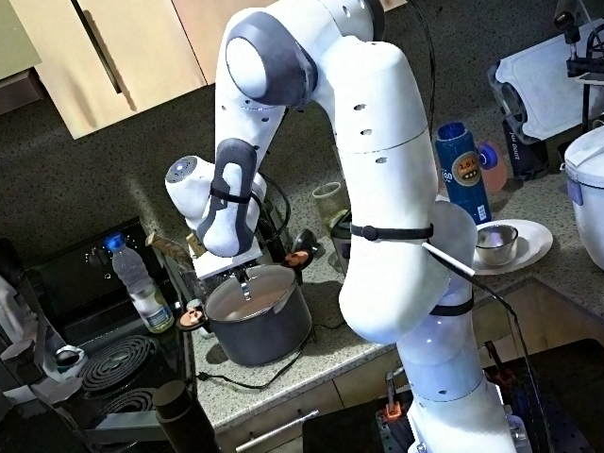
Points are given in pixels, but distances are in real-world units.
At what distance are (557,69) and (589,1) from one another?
0.933 feet

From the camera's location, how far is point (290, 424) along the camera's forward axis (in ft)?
3.664

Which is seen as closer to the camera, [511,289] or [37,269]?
[511,289]

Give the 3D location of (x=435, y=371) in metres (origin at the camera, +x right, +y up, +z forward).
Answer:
(0.183, -0.199, 0.725)

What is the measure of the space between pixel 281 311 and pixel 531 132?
0.796 meters

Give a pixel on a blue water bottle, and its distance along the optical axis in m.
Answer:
[461,153], 1.286 m

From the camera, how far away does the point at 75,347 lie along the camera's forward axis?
4.542 ft

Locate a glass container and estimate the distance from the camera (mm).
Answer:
(327, 208), 1558 mm

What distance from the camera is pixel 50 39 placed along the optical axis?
3.484 ft

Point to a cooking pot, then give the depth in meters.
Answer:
(295, 325), 1.176 meters

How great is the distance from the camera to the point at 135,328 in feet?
4.717

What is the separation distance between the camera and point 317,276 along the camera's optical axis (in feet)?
4.790

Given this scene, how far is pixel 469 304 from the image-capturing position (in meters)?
0.722

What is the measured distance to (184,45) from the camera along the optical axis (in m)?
1.129

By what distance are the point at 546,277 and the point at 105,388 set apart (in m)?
1.009

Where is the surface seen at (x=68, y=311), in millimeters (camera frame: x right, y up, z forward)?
(-650, -238, 1450)

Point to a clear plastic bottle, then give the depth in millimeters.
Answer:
(153,320), 1350 millimeters

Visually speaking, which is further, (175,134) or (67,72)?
(175,134)

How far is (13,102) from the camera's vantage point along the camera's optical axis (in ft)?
3.454

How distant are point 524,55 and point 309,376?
0.997 m

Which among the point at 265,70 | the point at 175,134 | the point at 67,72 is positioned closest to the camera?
the point at 265,70
